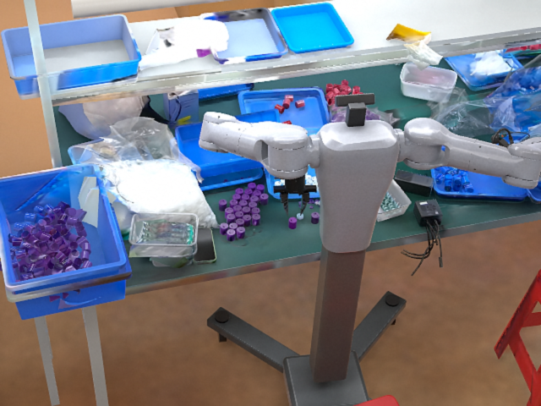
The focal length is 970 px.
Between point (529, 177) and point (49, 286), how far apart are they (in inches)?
55.43

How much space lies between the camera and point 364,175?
106.86 inches

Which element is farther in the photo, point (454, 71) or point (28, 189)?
point (454, 71)

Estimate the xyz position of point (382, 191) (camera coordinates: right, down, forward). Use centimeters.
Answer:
(32.2, -3.3, 277.4)

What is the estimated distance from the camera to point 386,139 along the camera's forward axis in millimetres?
2680

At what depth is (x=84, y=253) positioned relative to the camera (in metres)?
2.954

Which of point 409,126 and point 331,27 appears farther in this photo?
point 331,27

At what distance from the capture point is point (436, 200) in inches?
128.72

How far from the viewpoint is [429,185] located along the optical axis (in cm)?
332.5

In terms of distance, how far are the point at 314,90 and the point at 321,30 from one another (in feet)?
1.540

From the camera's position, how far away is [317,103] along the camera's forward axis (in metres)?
3.714

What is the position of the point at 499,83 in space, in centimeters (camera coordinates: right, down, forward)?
(90.7, -47.4, 382.6)

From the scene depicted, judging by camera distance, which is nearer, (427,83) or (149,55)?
(149,55)

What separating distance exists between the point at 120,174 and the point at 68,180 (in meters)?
0.175

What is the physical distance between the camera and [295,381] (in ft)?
11.365

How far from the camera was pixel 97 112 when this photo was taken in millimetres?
3448

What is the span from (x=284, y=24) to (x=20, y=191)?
1.046 meters
